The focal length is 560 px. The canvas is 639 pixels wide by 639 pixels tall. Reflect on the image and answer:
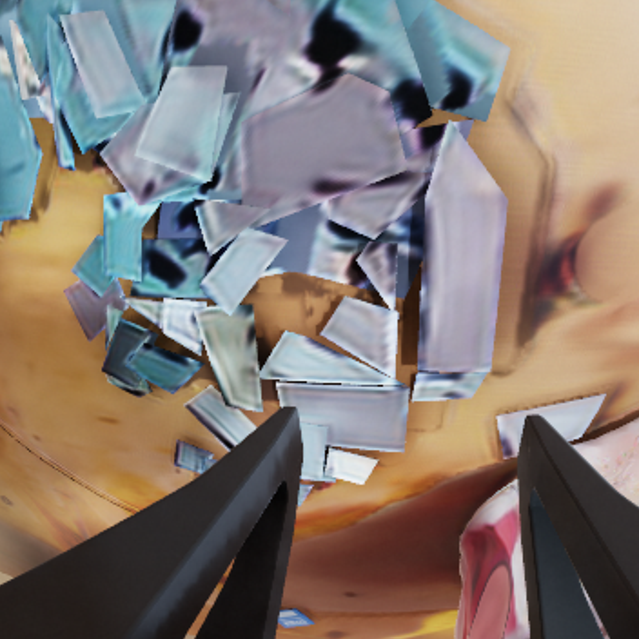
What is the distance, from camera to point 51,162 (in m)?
0.206

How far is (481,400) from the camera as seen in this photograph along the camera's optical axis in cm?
21.7

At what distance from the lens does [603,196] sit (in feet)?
0.555

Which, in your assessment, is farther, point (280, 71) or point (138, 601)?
point (280, 71)

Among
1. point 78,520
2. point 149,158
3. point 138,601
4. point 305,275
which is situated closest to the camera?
point 138,601

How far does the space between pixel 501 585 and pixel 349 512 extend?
0.086m

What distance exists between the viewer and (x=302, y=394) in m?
0.227

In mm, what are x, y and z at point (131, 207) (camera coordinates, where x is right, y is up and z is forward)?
(-71, 39, 199)

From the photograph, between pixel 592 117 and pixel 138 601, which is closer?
pixel 138 601

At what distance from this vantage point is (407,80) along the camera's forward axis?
159 mm

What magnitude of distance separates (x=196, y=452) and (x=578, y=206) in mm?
198

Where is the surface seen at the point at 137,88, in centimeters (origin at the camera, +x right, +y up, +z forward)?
(-6.4, 7.5, 17.2)

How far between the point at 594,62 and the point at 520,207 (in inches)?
2.20

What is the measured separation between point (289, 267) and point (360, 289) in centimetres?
2.7

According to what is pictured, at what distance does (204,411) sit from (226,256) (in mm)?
81

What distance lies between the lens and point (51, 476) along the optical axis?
0.302m

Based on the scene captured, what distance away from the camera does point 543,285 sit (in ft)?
0.620

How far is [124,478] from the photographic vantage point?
28.5cm

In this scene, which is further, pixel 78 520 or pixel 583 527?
pixel 78 520

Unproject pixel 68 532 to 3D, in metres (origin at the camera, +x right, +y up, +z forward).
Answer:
(-0.168, -0.143, 0.329)

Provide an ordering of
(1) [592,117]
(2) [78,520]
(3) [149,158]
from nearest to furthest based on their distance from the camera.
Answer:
(1) [592,117] → (3) [149,158] → (2) [78,520]

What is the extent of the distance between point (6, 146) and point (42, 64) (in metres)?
0.040

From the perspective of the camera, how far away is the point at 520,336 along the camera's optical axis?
200 mm
